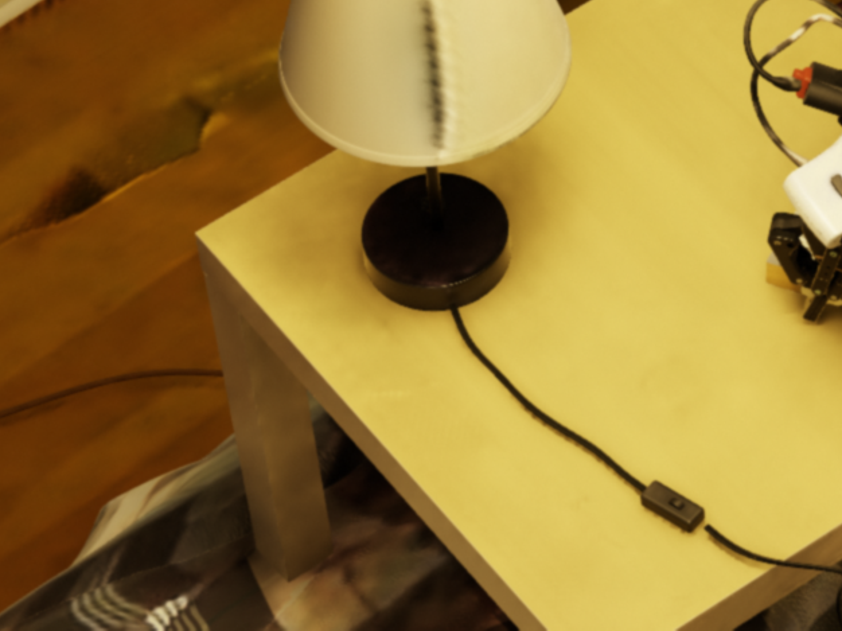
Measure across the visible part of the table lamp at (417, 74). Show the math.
Real span ≈ 21.2 cm
Opposite edges: (279, 43), (552, 105)
Apparent span = √((552 − 279)² + (105 − 43)²) = 280 px
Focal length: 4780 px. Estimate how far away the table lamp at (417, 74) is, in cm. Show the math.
Depth = focal length × real span ÷ apparent span = 4780 × 21.2 ÷ 280 = 361.9 cm
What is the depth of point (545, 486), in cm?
369.6
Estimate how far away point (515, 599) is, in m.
3.64
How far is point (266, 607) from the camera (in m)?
4.18
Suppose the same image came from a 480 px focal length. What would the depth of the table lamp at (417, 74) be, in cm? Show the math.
Depth = focal length × real span ÷ apparent span = 480 × 21.2 ÷ 280 = 36.3 cm
